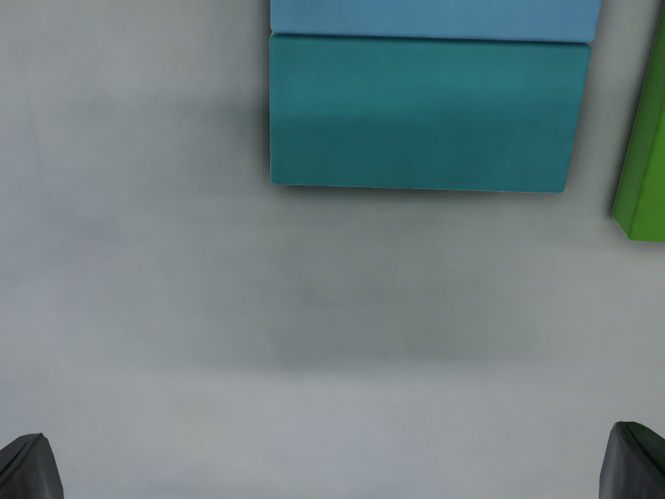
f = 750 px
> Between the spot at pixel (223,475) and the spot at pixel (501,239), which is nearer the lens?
The spot at pixel (501,239) sits closer.
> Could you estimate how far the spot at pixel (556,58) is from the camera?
I'd estimate 146 millimetres.
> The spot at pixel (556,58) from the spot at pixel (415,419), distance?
~105 millimetres
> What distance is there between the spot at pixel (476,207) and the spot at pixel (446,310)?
Around 29 millimetres, point to point.
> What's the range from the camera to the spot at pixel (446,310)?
Around 189 millimetres.
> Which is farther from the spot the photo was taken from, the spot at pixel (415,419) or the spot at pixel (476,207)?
The spot at pixel (415,419) is the farther one.
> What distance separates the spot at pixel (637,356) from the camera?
Roughly 195 millimetres from the viewpoint.
